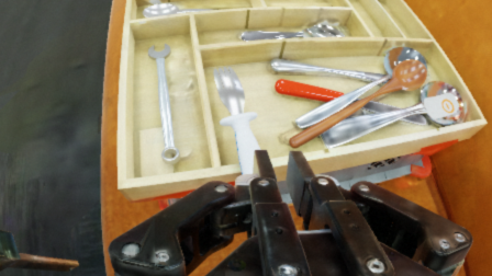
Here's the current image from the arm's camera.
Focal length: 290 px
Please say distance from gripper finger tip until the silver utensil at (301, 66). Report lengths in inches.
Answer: 8.0
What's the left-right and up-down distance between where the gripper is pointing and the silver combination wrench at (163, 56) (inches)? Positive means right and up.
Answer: (-4.2, 2.0)
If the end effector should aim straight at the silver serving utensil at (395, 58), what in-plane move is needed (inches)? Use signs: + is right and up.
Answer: (8.1, 2.2)
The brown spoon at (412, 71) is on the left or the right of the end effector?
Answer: right
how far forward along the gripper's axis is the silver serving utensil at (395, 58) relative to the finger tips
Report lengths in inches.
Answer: 8.6
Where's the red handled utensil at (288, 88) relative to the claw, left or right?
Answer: right
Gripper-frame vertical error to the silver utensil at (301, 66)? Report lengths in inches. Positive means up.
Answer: 1.5
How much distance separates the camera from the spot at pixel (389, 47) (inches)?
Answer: 13.9
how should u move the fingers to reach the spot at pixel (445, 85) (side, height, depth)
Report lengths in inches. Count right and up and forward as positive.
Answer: (10.7, 1.2, 7.0)
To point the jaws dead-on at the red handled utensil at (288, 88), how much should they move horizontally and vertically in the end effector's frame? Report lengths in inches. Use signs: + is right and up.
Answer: (1.5, 0.7)
